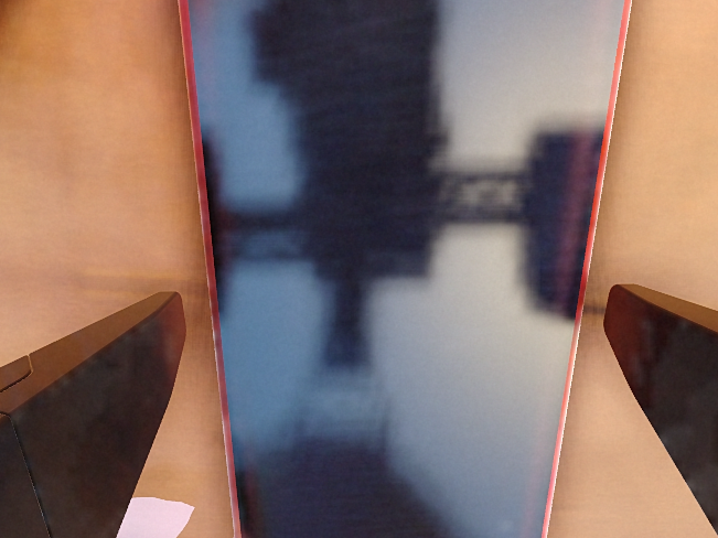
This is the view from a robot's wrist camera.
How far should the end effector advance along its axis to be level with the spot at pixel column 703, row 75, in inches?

0.6in

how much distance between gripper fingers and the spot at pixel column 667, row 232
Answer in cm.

6.2cm

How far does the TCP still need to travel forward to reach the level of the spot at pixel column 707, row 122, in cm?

1.4cm

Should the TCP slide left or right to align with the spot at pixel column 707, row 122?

right

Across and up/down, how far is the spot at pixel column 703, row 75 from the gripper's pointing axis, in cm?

5.9cm to the right, 4.5cm up

